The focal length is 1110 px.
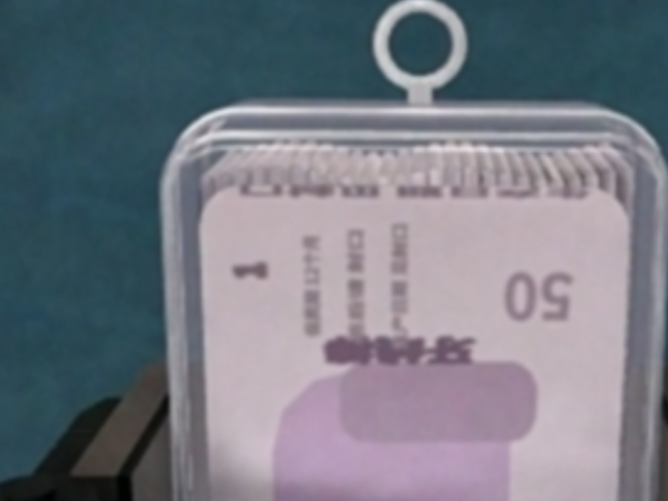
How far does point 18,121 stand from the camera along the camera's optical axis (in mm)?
242

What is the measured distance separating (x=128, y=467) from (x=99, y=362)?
0.439 feet

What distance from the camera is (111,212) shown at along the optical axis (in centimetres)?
24.4

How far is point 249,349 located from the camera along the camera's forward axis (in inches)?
5.16

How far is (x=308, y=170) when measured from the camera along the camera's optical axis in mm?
130

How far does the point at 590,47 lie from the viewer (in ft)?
0.738

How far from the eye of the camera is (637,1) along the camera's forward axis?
222 millimetres

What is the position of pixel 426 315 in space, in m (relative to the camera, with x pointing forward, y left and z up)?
(0.128, -0.011, -0.007)

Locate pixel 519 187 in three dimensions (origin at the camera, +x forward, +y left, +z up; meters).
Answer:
(0.124, -0.021, 0.007)

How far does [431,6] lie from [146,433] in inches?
2.40

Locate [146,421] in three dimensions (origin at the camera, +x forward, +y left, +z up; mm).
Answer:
(134, 22, -20)

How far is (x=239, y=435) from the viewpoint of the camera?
13.4 centimetres

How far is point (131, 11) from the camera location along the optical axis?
0.233 m

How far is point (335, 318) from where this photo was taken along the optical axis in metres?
0.129

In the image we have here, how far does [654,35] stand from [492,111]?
4.23 inches
